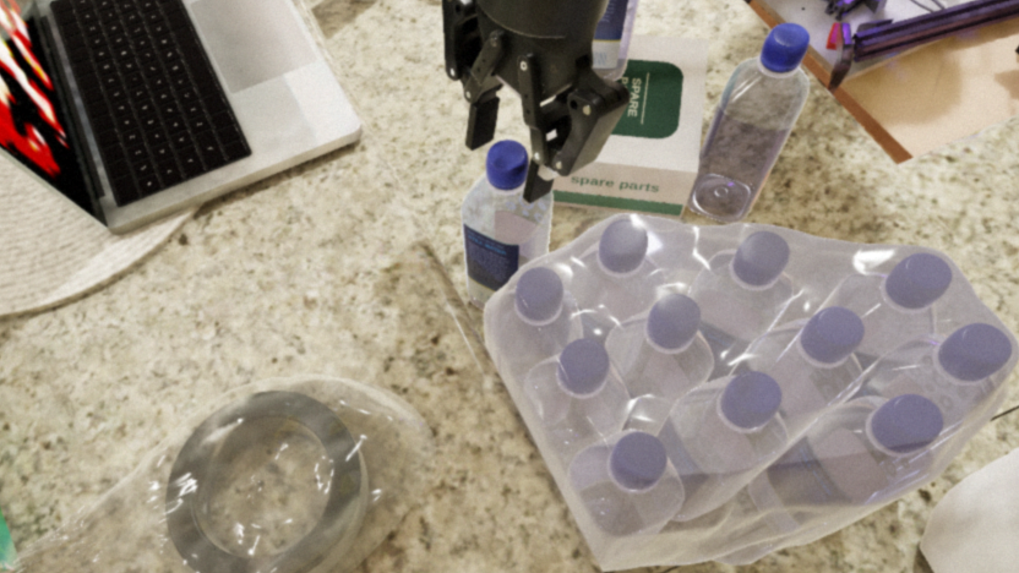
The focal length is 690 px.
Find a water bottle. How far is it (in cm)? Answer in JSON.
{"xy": [745, 167], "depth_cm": 58.2}
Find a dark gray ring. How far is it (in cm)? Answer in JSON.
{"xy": [257, 486], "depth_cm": 42.4}
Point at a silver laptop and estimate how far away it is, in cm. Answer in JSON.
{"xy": [180, 81], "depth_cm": 60.3}
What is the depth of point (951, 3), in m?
0.885
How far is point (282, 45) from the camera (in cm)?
61.2
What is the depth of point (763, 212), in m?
0.655
